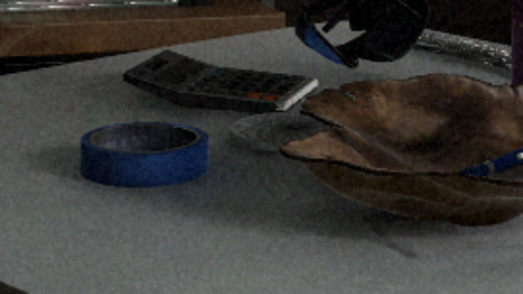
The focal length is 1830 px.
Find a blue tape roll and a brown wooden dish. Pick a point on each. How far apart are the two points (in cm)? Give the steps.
Blue tape roll: at (165, 155), depth ≈ 128.7 cm
Brown wooden dish: at (410, 124), depth ≈ 134.9 cm
Gap across the image ≈ 17.3 cm
Depth gap = 134.9 - 128.7 = 6.2 cm
Distance = √(gap across the image² + depth gap²) = √(17.3² + 6.2²) = 18.4 cm
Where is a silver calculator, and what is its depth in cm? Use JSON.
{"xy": [190, 88], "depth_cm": 151.6}
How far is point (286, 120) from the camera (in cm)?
145.1
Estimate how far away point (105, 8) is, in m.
1.86
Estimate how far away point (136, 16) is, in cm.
182.7
